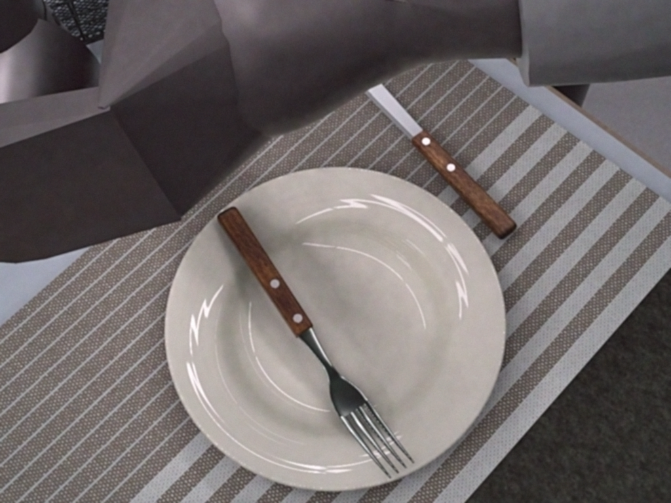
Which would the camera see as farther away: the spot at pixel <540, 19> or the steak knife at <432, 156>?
The steak knife at <432, 156>.

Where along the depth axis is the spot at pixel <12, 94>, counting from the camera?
0.26 meters.

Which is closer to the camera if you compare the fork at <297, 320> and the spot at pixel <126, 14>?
The spot at pixel <126, 14>.

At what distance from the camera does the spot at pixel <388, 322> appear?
0.60 meters.

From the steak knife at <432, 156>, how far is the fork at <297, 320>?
0.16 meters.

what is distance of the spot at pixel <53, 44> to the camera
0.28 meters.

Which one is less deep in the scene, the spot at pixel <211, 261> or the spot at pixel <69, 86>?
The spot at pixel <69, 86>.

